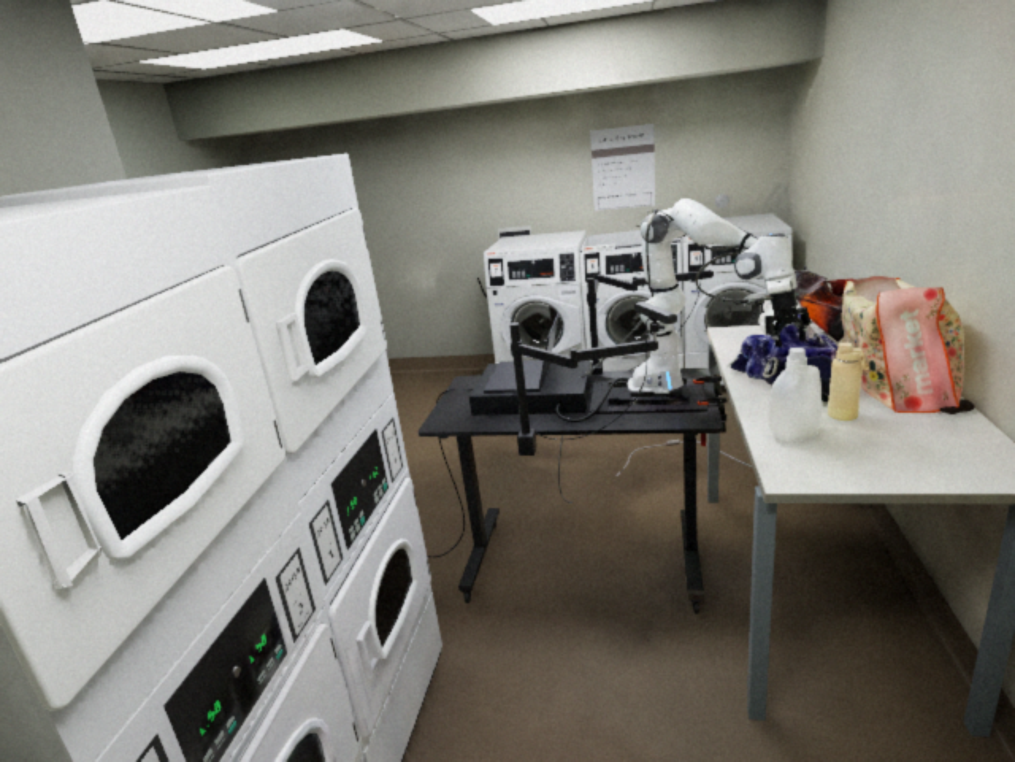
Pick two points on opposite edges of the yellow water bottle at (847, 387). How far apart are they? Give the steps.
Real size ≈ 24.2 cm
Edges: (845, 420), (851, 349)
Size in pixels = √((851 − 845)² + (420 − 349)²) = 71 px
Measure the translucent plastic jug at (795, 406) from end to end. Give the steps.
Real size ≈ 26.3 cm
Edges: (795, 360), (795, 440)
Size in pixels = 440 − 360 = 80 px
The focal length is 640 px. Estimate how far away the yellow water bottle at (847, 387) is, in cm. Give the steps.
Distance = focal length × real size / size in pixels = 640 × 24.2 / 71 = 218.1 cm
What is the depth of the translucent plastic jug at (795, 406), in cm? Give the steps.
Distance = focal length × real size / size in pixels = 640 × 26.3 / 80 = 210.4 cm
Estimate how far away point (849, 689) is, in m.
2.244
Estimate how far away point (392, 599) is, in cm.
202.9
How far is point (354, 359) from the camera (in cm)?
182.4
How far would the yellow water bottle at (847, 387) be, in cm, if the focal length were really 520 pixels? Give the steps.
Distance = focal length × real size / size in pixels = 520 × 24.2 / 71 = 177.2 cm
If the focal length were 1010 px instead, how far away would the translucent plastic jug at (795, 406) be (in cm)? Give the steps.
Distance = focal length × real size / size in pixels = 1010 × 26.3 / 80 = 332.0 cm
